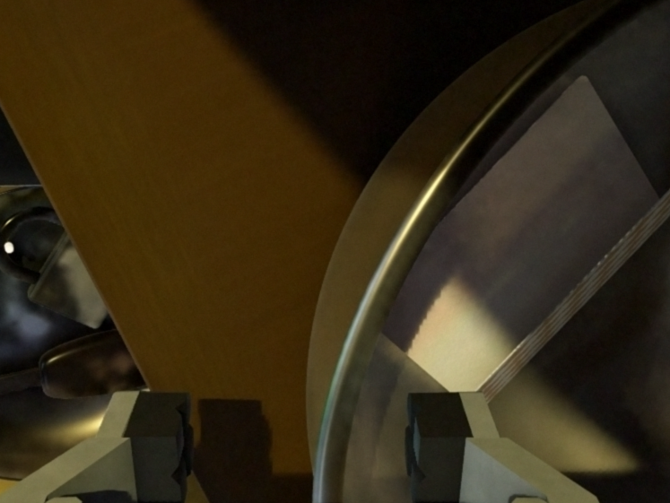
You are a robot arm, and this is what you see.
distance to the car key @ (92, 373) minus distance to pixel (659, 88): 0.09m
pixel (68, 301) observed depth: 0.30m
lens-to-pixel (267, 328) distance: 0.21m
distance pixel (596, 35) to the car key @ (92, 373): 0.25m
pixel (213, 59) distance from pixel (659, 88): 0.13m
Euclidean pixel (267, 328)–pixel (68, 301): 0.12m
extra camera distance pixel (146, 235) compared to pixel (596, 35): 0.06m
